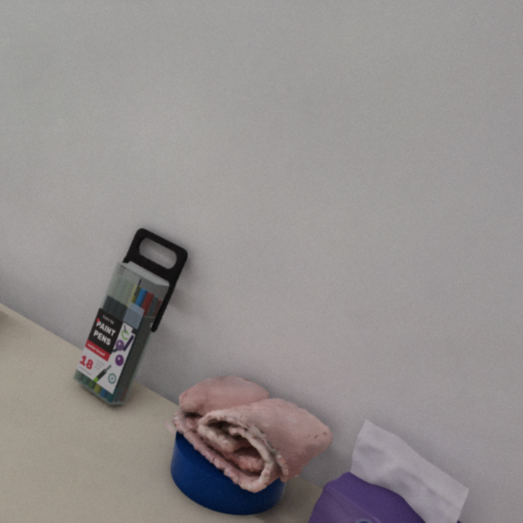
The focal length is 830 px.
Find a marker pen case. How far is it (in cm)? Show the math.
Location: (111, 356)
Opposite edges: (94, 394), (162, 237)
Size in the image = √((162 − 94)² + (394 − 237)²) = 171 px
True size ≈ 19.5 cm
Depth = focal length × true size ÷ size in the image = 830 × 19.5 ÷ 171 = 94.6 cm
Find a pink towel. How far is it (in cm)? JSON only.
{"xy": [239, 449], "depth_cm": 80.4}
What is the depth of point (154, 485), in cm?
83.5
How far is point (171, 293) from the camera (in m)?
0.93
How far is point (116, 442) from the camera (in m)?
0.89
